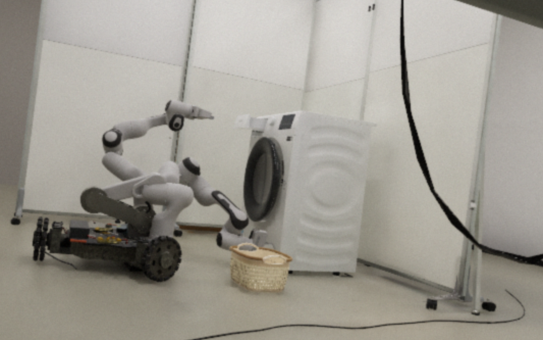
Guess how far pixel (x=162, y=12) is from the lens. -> 3.57 metres.
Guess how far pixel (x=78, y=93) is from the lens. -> 3.37 metres.
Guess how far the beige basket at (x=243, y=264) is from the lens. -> 2.17 metres.
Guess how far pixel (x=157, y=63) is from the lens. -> 3.57 metres.
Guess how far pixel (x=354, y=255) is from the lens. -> 2.80 metres.
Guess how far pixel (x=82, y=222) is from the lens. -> 2.32 metres.
